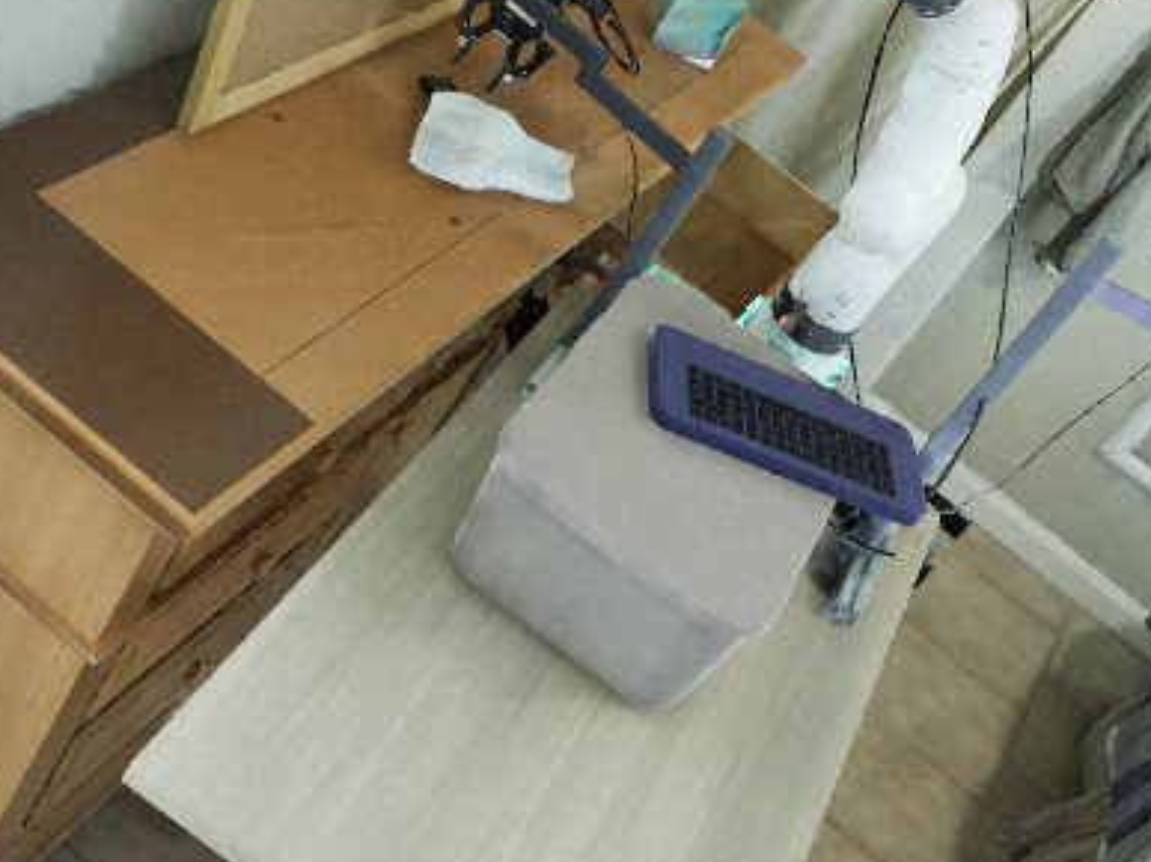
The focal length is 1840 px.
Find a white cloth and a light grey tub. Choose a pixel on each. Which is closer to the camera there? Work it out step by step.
White cloth: pixel (465, 156), depth ≈ 237.5 cm
Light grey tub: pixel (652, 503), depth ≈ 199.5 cm
Comparison: 199.5 < 237.5
Answer: light grey tub
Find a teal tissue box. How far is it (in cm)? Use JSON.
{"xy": [697, 1], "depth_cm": 290.0}
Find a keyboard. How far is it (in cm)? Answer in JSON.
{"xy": [694, 373], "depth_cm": 217.2}
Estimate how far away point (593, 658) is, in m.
2.018
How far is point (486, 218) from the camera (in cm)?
234.7
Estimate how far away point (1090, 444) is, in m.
3.912
